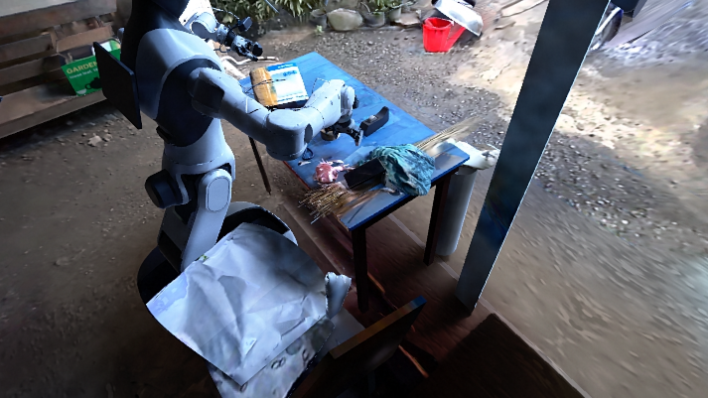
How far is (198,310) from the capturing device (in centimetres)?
132.5

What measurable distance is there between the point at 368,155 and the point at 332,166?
0.16m

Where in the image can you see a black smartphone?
(359, 176)

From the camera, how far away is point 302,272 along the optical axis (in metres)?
1.40

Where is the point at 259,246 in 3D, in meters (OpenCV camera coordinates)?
(-0.388, 0.196, 1.499)

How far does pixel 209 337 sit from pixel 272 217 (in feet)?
2.84

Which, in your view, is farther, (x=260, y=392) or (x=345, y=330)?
(x=345, y=330)

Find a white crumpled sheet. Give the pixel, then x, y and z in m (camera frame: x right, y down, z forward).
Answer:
[235, 311], at (-0.423, 0.402, 1.305)

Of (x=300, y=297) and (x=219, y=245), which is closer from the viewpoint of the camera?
(x=300, y=297)

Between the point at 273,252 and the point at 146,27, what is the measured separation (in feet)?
2.84

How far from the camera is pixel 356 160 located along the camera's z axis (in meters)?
1.45

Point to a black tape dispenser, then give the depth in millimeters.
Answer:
[370,125], 1559 millimeters

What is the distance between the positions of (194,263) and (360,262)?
67.8cm

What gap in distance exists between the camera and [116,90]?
1.11 meters

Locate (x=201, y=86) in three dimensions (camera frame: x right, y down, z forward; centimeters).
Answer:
(-43.1, -31.7, 103.4)

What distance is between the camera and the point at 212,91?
1.03 m

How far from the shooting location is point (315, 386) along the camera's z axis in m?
0.97

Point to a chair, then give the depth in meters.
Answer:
[358,352], 1.026 meters

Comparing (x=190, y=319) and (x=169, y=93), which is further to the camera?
(x=190, y=319)

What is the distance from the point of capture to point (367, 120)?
1573 millimetres

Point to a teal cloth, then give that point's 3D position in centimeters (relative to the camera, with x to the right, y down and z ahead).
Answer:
(408,174), at (20.3, -9.2, 134.3)

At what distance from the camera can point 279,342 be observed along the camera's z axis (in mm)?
1218
